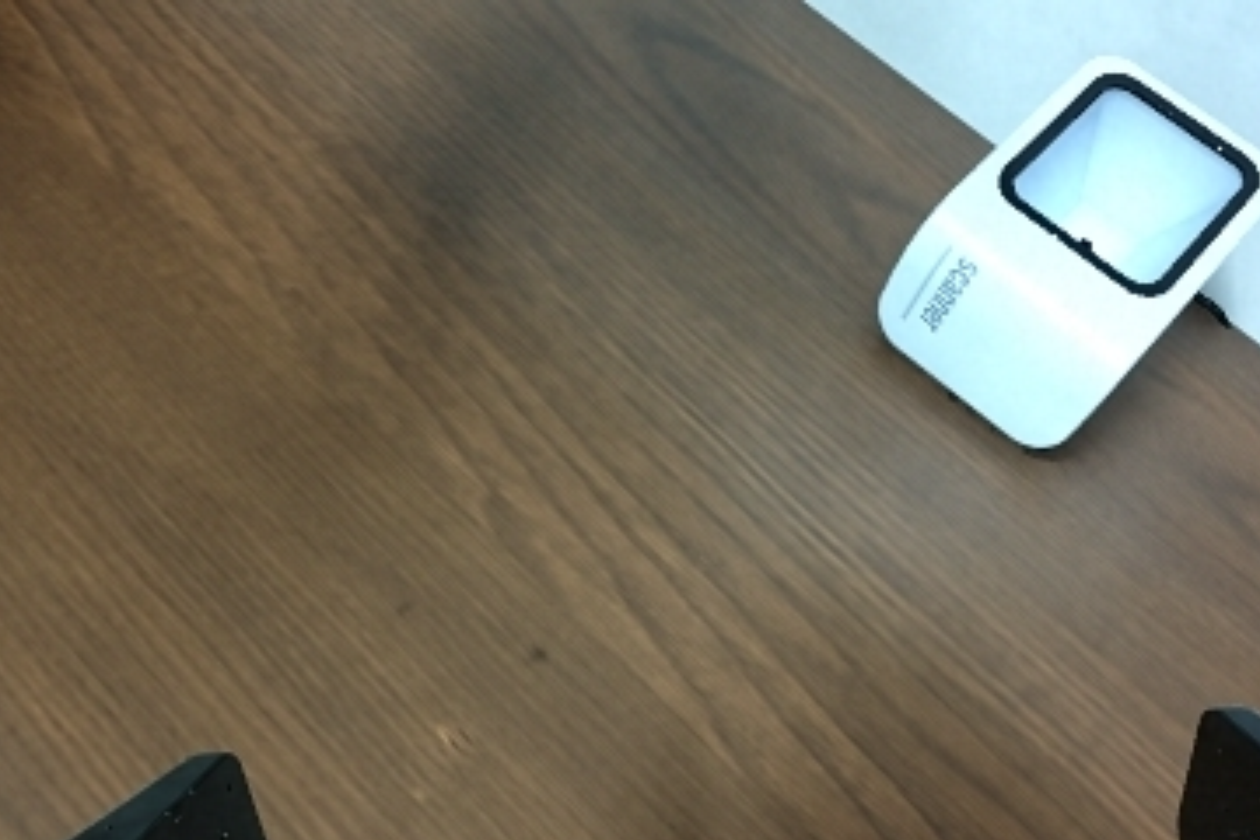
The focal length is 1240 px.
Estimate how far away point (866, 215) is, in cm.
53.0
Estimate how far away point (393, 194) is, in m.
0.44
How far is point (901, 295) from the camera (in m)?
0.46
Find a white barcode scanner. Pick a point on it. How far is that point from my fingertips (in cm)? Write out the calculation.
Where the fingertips would meet: pixel (723, 794), depth ≈ 9.6 cm
White barcode scanner: pixel (1048, 229), depth ≈ 44.2 cm
Ahead = object depth - fingertip depth = 44.2 - 9.6 = 34.6 cm
Right of the fingertips ≈ 12.5 cm
Down from the fingertips ≈ -12.0 cm
Total distance = √(ahead² + right² + down²) = √(34.6² + 12.5² + (-12.0)²) = 38.7 cm
